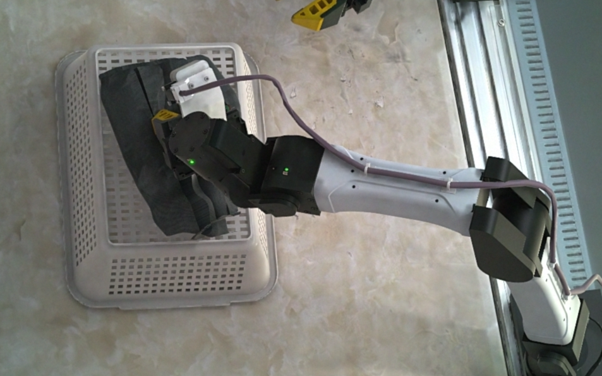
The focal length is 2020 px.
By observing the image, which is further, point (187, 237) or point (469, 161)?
point (469, 161)

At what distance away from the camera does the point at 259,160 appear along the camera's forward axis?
223.5 centimetres

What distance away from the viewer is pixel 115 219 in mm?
2533

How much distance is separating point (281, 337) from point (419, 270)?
0.202 meters

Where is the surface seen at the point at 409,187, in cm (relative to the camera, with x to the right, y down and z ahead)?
(11.6, -0.1, 216.5)

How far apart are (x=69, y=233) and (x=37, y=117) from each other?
0.162 m

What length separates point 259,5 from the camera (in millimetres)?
2674

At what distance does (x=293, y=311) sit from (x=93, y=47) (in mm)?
412

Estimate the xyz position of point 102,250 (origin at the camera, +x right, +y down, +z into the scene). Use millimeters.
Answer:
(-238, 75, 2412)

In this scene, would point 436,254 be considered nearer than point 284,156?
No

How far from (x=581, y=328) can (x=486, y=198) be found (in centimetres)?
29.9

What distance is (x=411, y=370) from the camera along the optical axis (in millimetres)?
2522

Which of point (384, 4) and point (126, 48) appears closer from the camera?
point (126, 48)

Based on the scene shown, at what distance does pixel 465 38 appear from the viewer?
2.706m

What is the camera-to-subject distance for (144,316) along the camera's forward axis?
2493mm

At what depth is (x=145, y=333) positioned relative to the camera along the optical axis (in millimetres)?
2486

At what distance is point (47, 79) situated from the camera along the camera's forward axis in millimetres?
2588

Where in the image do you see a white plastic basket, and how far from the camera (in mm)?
(83, 275), 2467 mm
